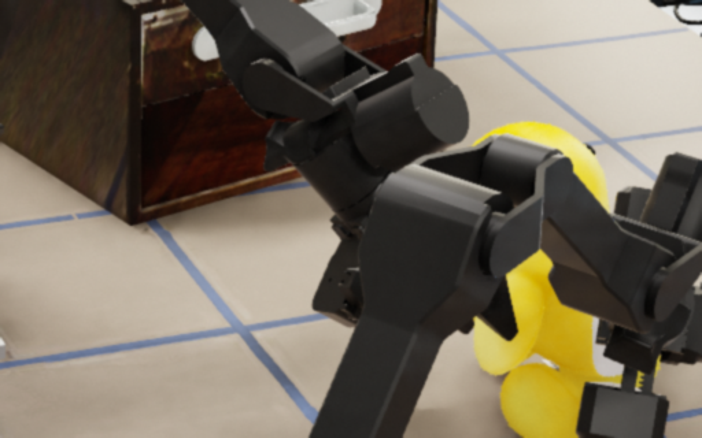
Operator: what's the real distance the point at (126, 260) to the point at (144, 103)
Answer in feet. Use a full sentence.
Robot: The actual distance between the point at (126, 260) and the point at (144, 103) is close to 0.5 ft.
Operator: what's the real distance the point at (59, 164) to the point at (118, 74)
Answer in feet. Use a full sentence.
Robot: The actual distance between the point at (59, 164) and the point at (118, 74) is close to 0.5 ft.
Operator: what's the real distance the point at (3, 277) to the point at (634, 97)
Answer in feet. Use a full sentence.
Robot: The actual distance between the point at (3, 277) and the point at (634, 97) is close to 2.4 ft.
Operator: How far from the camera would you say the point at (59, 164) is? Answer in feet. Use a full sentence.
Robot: The depth of the point at (59, 164) is 7.3 ft.
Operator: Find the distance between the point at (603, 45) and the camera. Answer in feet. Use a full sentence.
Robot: From where the picture was taken, the point at (603, 45) is about 8.6 ft away.
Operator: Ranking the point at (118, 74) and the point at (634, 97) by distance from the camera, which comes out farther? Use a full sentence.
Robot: Of the two, the point at (118, 74) and the point at (634, 97), the farther is the point at (634, 97).
